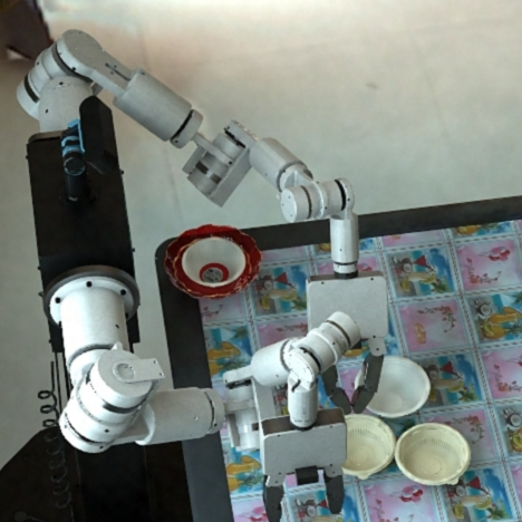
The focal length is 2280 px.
the cream bowl near (418, 451) span across - 0.5 ft
the white bowl near (206, 255)_width - 0.4 ft
point-to-point distance the cream bowl near (418, 451)–the large red plate near (181, 241) - 2.4 ft
